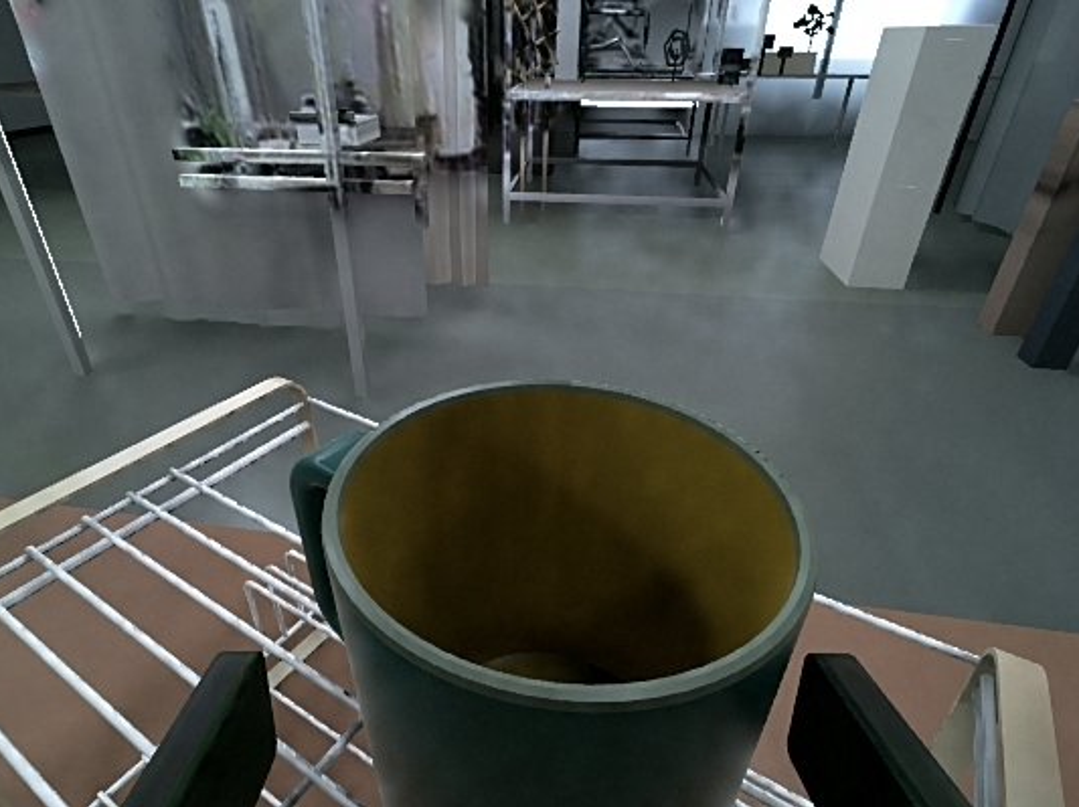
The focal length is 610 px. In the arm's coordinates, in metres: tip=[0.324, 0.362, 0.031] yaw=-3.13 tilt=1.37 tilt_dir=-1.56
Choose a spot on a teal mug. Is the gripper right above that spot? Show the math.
Teal mug: pixel (555, 599)
Going straight down, the gripper lands at: (524, 803)
Offset right in the image ≈ 0.009 m
Offset up in the image ≈ 0.041 m
Image right, in the arm's axes = (cos(yaw), sin(yaw)) = (cos(-3.13), sin(-3.13)) = (-1.000, -0.012)
Image up, in the arm's axes = (-sin(yaw), cos(yaw)) = (0.012, -1.000)
Move = offset right * image right + offset up * image up = 0.009 * (-1.000, -0.012) + 0.041 * (0.012, -1.000) = (-0.009, -0.041) m
Goal = tip + move = (0.324, 0.362) + (-0.009, -0.041) = (0.315, 0.321) m
Length of the move = sqrt((-0.009)^2 + (-0.041)^2) = 0.042 m
Lined up (within 0.02 m)? 0.042 >= 0.02, so no
